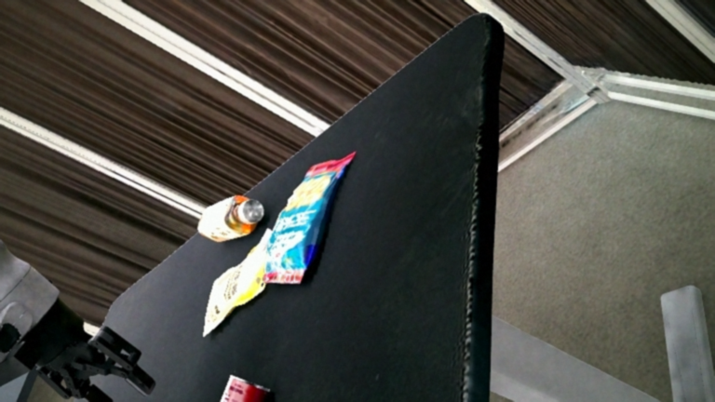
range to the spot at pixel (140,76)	1.78 m
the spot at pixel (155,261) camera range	2.15 m
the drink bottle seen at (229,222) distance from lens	1.18 m
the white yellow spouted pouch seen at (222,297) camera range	1.11 m
